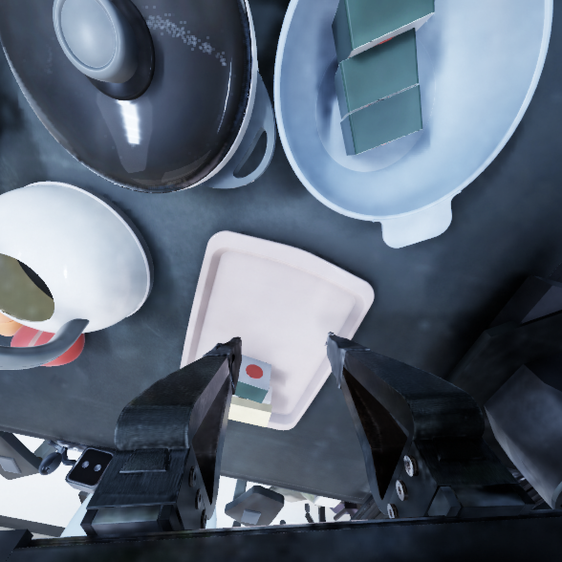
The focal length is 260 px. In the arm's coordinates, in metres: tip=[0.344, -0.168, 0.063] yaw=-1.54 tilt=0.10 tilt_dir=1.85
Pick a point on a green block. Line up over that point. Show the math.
Green block: pixel (356, 87)
Where the gripper would land: (289, 277)
Error right in the image ≈ 0.034 m
Error up in the image ≈ 0.122 m
Image right, in the arm's axes = (cos(yaw), sin(yaw)) = (cos(-1.54), sin(-1.54)) = (0.031, -1.000)
Image up, in the arm's axes = (-sin(yaw), cos(yaw)) = (1.000, 0.031)
Move = error right × image right + error up × image up = 0.034 × (0.031, -1.000) + 0.122 × (1.000, 0.031) = (0.123, -0.030) m
Target = tip + move = (0.344, -0.168) + (0.123, -0.030) = (0.467, -0.198) m
Length of the move = √(0.123² + (-0.030)²) = 0.127 m
Lined up already (within 0.02 m)? 0.127 ≥ 0.02, so no
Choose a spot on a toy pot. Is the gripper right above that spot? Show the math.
Toy pot: pixel (250, 131)
Where the gripper would land: (289, 277)
Error right in the image ≈ -0.021 m
Error up in the image ≈ 0.103 m
Image right, in the arm's axes = (cos(yaw), sin(yaw)) = (cos(-1.54), sin(-1.54)) = (0.031, -1.000)
Image up, in the arm's axes = (-sin(yaw), cos(yaw)) = (1.000, 0.031)
Move = error right × image right + error up × image up = -0.021 × (0.031, -1.000) + 0.103 × (1.000, 0.031) = (0.102, 0.024) m
Target = tip + move = (0.344, -0.168) + (0.102, 0.024) = (0.446, -0.144) m
Length of the move = √(0.102² + 0.024²) = 0.105 m
Lined up (within 0.02 m)? 0.105 ≥ 0.02, so no
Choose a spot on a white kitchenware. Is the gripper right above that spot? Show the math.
White kitchenware: pixel (36, 244)
Where the gripper would land: (289, 277)
Error right in the image ≈ -0.158 m
Error up in the image ≈ 0.044 m
Image right, in the arm's axes = (cos(yaw), sin(yaw)) = (cos(-1.54), sin(-1.54)) = (0.031, -1.000)
Image up, in the arm's axes = (-sin(yaw), cos(yaw)) = (1.000, 0.031)
Move = error right × image right + error up × image up = -0.158 × (0.031, -1.000) + 0.044 × (1.000, 0.031) = (0.039, 0.159) m
Target = tip + move = (0.344, -0.168) + (0.039, 0.159) = (0.383, -0.009) m
Length of the move = √(0.039² + 0.159²) = 0.164 m
Lined up (within 0.02 m)? 0.164 ≥ 0.02, so no
